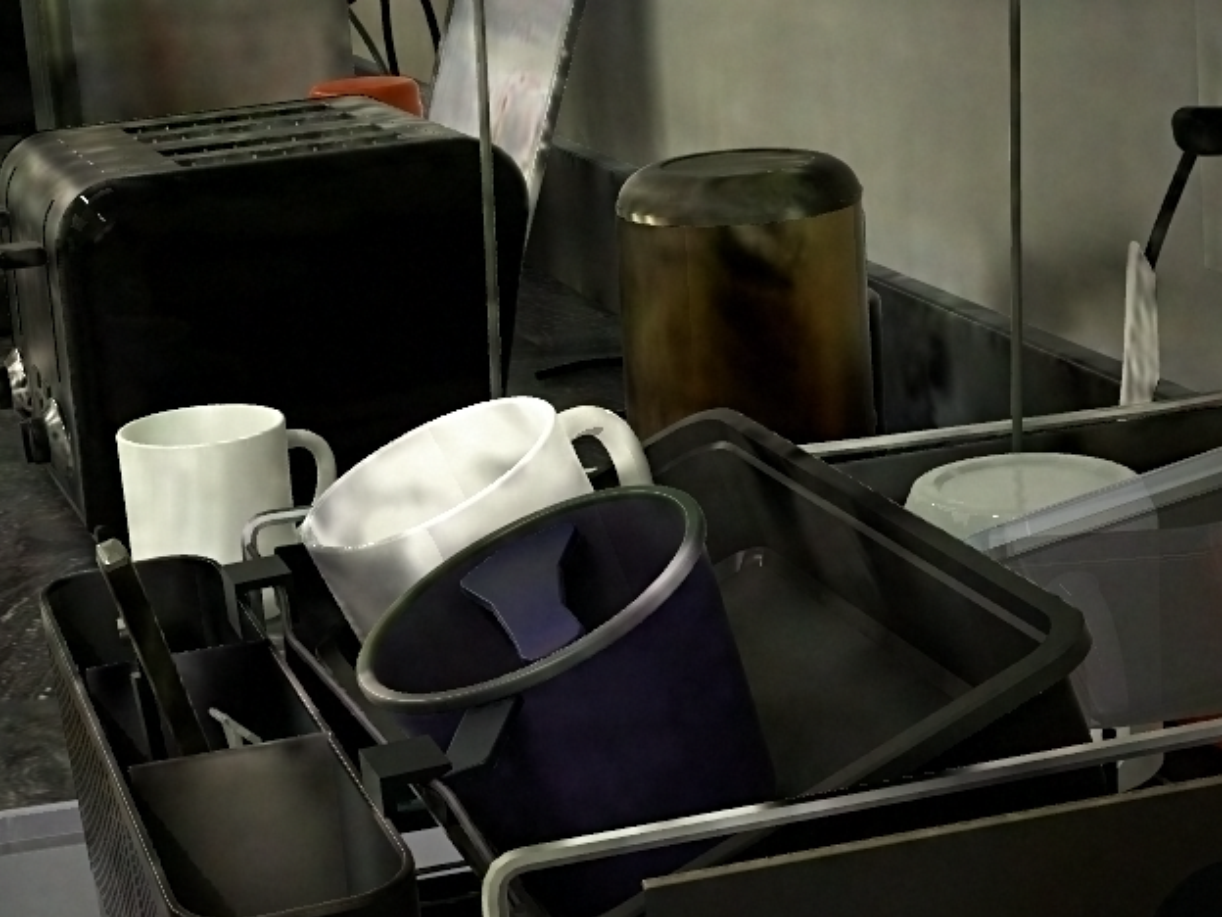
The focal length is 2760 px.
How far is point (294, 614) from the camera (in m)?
0.783
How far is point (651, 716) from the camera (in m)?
0.650
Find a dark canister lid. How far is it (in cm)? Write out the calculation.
Location: (686, 200)
Endpoints: (619, 194), (857, 179)
Apparent size = √((857 - 619)² + (194 - 179)²) = 238 px
Real size ≈ 9.6 cm
Distance from the camera = focal length × real size / apparent size = 2760 × 9.6 / 238 = 111.3 cm
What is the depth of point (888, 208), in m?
1.441
